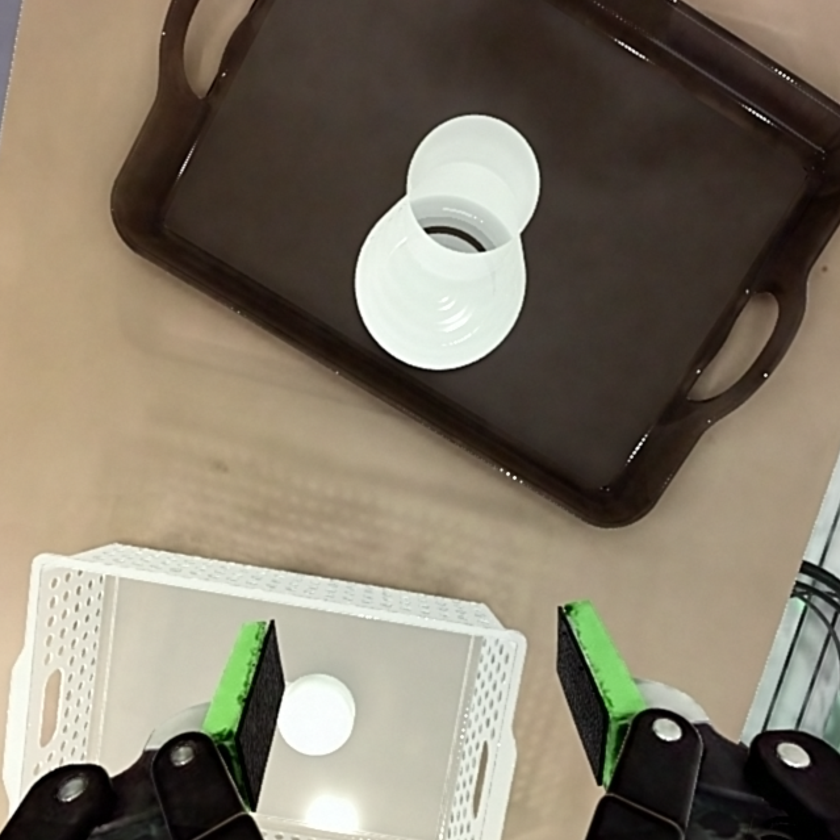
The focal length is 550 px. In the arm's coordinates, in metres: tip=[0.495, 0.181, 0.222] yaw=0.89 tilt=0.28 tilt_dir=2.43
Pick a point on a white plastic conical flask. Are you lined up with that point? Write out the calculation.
White plastic conical flask: at (464, 296)
Going straight down, the gripper lands at: (403, 497)
Error right in the picture: about 0.034 m
Error up in the picture: about 0.111 m
Picture right, in the arm's axes = (cos(yaw), sin(yaw)) = (cos(0.89), sin(0.89)) = (0.629, 0.777)
Picture up, in the arm's axes = (-sin(yaw), cos(yaw)) = (-0.777, 0.629)
Move = error right * picture right + error up * picture up = 0.034 * (0.629, 0.777) + 0.111 * (-0.777, 0.629) = (-0.065, 0.096) m
Goal = tip + move = (0.495, 0.181) + (-0.065, 0.096) = (0.430, 0.277) m
Distance to move = sqrt((-0.065)^2 + 0.096^2) = 0.116 m
Lined up (within 0.02 m)? 0.116 >= 0.02, so no
